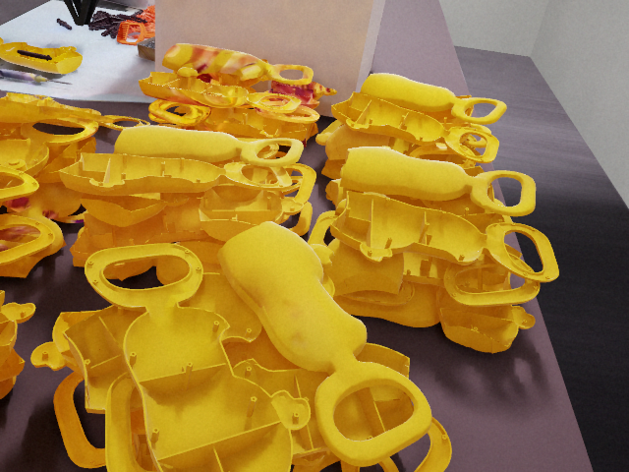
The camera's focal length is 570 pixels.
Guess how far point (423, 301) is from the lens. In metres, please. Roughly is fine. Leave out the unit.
0.61
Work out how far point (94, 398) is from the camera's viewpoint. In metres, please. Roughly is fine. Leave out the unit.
0.39
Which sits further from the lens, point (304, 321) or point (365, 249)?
point (365, 249)
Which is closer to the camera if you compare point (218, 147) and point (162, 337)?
point (162, 337)
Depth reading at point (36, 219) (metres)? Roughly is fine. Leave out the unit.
0.62
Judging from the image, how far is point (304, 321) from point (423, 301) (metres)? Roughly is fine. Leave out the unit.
0.22
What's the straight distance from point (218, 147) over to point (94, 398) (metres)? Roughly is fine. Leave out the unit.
0.33
